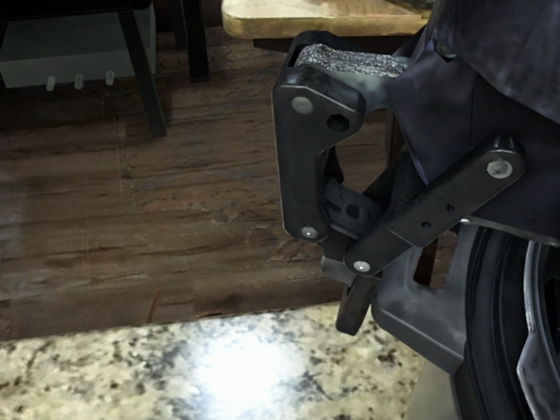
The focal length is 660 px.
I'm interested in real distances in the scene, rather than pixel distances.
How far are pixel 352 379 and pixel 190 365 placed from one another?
0.343 feet

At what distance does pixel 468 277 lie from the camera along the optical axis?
0.715 ft

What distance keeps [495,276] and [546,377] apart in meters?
0.05

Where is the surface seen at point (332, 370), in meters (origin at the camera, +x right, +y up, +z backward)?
(0.034, -0.102, -0.428)

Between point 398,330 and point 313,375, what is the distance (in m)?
0.23

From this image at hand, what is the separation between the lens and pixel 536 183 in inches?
6.48

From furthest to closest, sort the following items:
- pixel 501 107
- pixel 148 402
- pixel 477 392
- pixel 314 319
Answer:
pixel 314 319 > pixel 148 402 > pixel 477 392 > pixel 501 107

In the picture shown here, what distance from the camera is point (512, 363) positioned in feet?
0.65

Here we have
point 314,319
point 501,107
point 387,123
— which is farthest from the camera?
point 387,123

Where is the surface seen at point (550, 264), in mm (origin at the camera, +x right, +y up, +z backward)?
(111, -22, -274)

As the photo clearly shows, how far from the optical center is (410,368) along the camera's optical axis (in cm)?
42.7

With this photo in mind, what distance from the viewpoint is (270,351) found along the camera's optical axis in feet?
1.44

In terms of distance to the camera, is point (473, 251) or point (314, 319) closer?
point (473, 251)

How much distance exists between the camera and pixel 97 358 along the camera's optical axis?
1.446ft

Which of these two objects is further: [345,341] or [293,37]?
[293,37]

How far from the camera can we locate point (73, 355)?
44.3cm

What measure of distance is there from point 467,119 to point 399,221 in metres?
0.04

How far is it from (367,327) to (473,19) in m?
0.34

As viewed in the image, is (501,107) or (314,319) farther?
(314,319)

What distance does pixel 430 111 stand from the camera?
6.17 inches

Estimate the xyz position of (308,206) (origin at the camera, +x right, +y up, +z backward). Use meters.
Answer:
(0.008, 0.001, -0.188)

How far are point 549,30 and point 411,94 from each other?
44 mm

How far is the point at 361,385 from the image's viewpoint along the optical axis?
420 mm
